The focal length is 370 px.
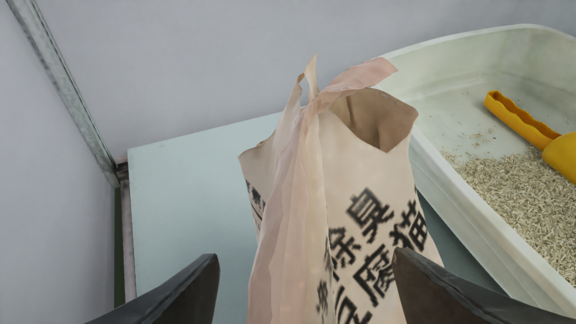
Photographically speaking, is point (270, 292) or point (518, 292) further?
point (518, 292)

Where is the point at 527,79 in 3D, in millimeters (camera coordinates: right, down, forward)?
(373, -129, 582)

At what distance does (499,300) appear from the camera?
0.283 ft

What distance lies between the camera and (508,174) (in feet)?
1.480

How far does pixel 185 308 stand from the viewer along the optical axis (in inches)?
4.15

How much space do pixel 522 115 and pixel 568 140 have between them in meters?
0.091

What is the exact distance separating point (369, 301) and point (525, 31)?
54.0cm

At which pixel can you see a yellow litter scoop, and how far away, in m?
(558,147), 0.445 m

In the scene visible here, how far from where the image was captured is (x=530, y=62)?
57.1cm

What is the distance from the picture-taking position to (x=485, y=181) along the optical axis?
0.449m

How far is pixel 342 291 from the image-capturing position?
7.47 inches

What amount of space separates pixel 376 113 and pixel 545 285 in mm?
174

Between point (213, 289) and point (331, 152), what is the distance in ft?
0.294

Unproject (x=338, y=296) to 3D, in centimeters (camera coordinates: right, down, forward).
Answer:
(2.5, 6.7, 18.7)

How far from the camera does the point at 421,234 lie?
211mm

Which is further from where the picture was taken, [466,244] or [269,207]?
[466,244]

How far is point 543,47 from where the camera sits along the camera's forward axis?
55.0cm

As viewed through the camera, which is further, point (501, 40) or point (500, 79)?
point (500, 79)
